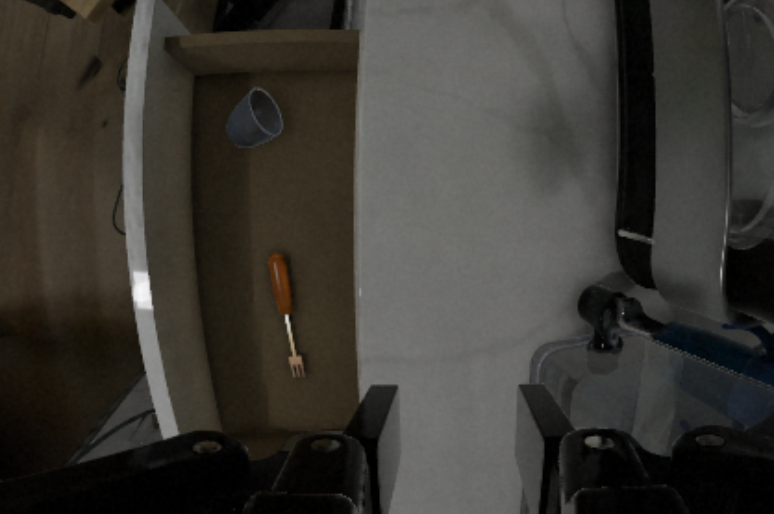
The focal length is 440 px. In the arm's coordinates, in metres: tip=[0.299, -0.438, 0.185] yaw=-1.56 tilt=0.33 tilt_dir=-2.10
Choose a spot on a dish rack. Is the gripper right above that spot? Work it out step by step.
Dish rack: pixel (658, 50)
Spot straight below the gripper: (370, 271)
Error right in the picture ≈ 0.185 m
Error up in the picture ≈ 0.155 m
Picture right, in the arm's axes = (cos(yaw), sin(yaw)) = (cos(-1.56), sin(-1.56)) = (0.011, -1.000)
Picture up, in the arm's axes = (-sin(yaw), cos(yaw)) = (1.000, 0.011)
Move = error right · picture right + error up · picture up = 0.185 · (0.011, -1.000) + 0.155 · (1.000, 0.011) = (0.157, -0.183) m
Target = tip + move = (0.299, -0.438) + (0.157, -0.183) = (0.456, -0.621) m
Length of the move = √(0.157² + (-0.183)²) = 0.241 m
Lined up (within 0.02 m)? 0.241 ≥ 0.02, so no
